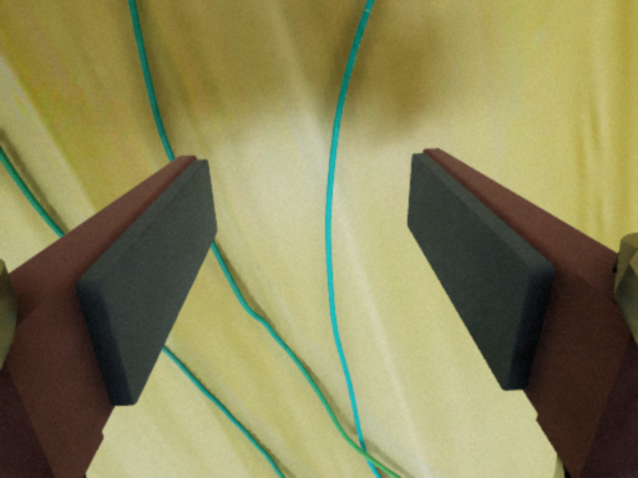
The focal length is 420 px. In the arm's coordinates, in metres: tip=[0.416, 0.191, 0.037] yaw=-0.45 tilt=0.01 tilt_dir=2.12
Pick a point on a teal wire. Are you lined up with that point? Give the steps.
Teal wire: pixel (330, 284)
Going straight down, the gripper lands at: (310, 150)
Gap right in the image: about 0.006 m
Gap up in the image: about -0.055 m
Image right, in the arm's axes = (cos(yaw), sin(yaw)) = (cos(-0.45), sin(-0.45)) = (0.900, -0.435)
Image up, in the arm's axes = (-sin(yaw), cos(yaw)) = (0.435, 0.900)
Move = gap right * image right + gap up * image up = 0.006 * (0.900, -0.435) + (-0.055) * (0.435, 0.900) = (-0.019, -0.052) m
New position = tip + move = (0.416, 0.191) + (-0.019, -0.052) = (0.397, 0.139) m
Length of the move = sqrt((-0.019)^2 + (-0.052)^2) = 0.055 m
Lined up (within 0.02 m)? 0.055 >= 0.02, so no
